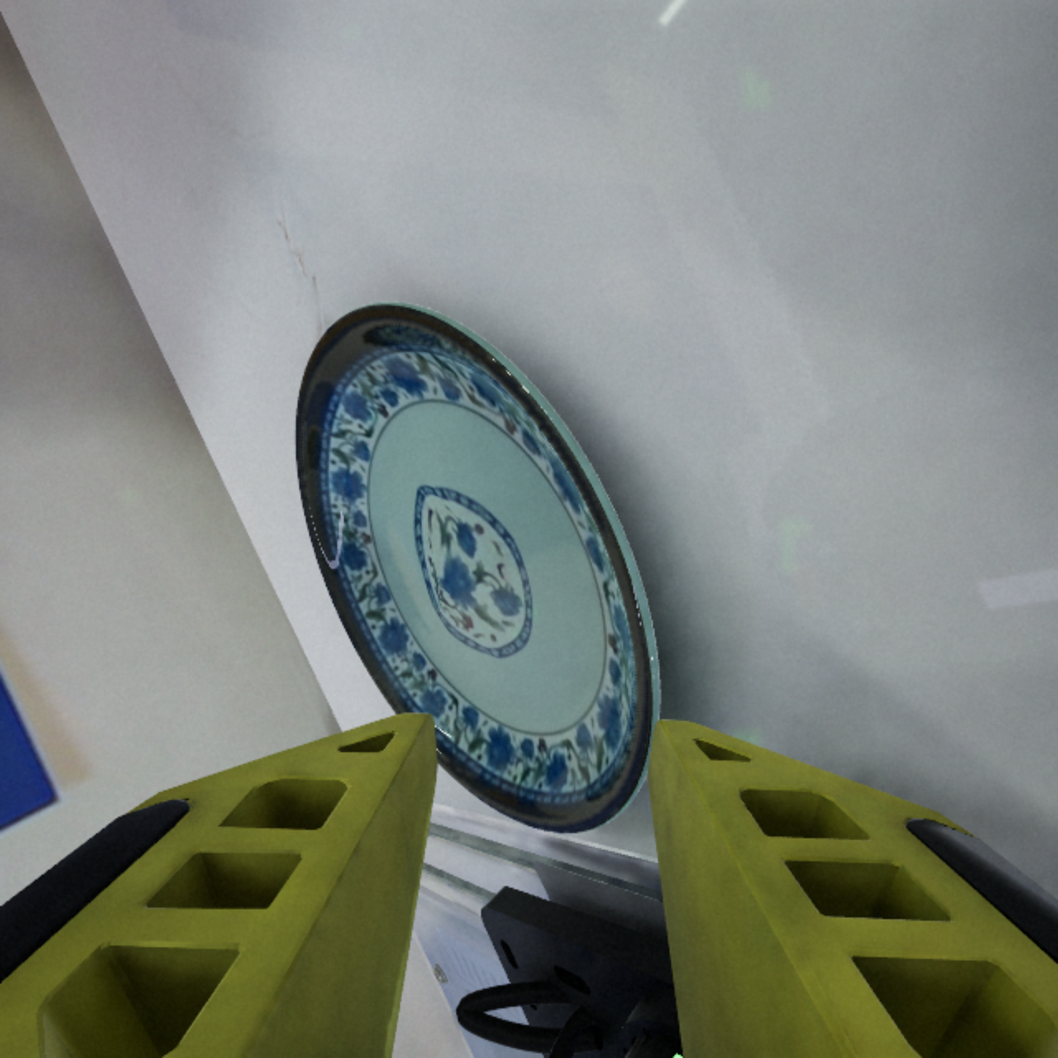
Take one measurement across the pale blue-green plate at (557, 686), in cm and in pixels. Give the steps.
Physical span: about 14.0 cm
Edge pixels: (350, 311), (606, 823)
Span in pixels = sqrt((606 - 350)^2 + (823 - 311)^2) = 572 px
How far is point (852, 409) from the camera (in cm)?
8.7
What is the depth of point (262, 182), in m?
0.193
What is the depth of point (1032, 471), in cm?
7.5
